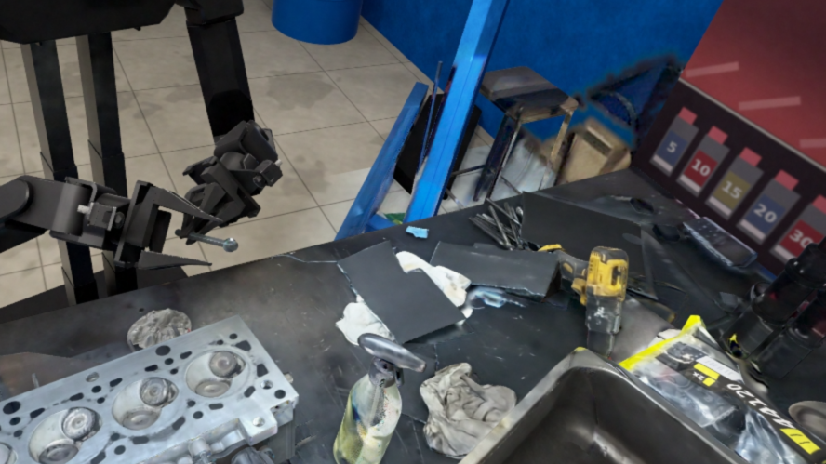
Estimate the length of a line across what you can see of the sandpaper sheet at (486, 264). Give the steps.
Actual span ≈ 22.7 cm
Edges: (431, 257), (552, 274)
Span in pixels = √((552 − 431)² + (274 − 257)²) = 122 px
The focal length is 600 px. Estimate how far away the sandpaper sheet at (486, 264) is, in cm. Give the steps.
Distance from the camera = focal length × actual span ÷ span in pixels = 600 × 22.7 ÷ 122 = 111.6 cm
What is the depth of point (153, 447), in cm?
63.0
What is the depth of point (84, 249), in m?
1.32
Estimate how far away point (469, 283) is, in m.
1.11
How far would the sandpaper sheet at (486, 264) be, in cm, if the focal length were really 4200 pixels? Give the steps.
Distance from the camera = focal length × actual span ÷ span in pixels = 4200 × 22.7 ÷ 122 = 781.5 cm
